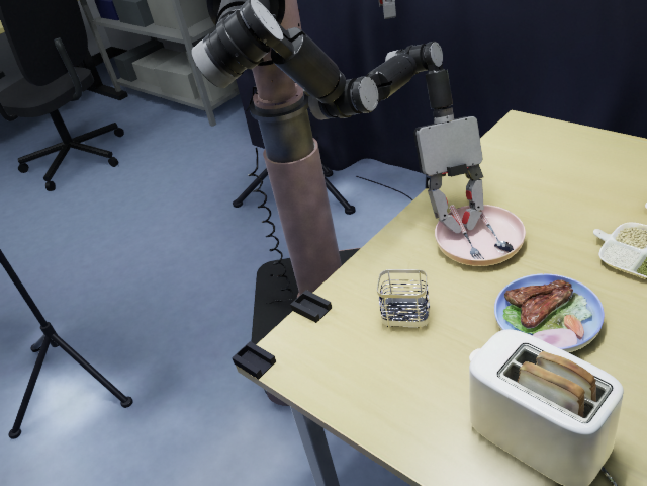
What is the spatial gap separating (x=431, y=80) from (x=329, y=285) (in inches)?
20.66

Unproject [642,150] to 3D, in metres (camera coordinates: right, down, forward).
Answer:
(0.854, -0.248, 1.694)

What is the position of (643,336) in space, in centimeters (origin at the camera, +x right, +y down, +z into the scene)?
(62.2, 18.2, 122.9)

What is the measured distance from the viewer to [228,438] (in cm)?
207.4

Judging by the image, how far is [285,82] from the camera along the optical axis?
1.613 metres

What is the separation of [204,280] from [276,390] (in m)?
1.502

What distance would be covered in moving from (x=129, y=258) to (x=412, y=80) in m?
1.501

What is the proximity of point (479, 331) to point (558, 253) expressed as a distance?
30.0 centimetres

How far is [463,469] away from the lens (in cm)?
108.0

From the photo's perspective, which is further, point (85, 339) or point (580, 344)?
point (85, 339)

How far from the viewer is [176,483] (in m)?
1.979

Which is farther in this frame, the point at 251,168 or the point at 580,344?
the point at 251,168

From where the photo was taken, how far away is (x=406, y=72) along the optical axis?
1.389m

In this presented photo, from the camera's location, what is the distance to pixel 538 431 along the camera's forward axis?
0.979 meters

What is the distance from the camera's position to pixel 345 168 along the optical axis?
3.212 m

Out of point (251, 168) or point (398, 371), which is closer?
point (398, 371)

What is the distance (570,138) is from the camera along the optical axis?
1795 millimetres
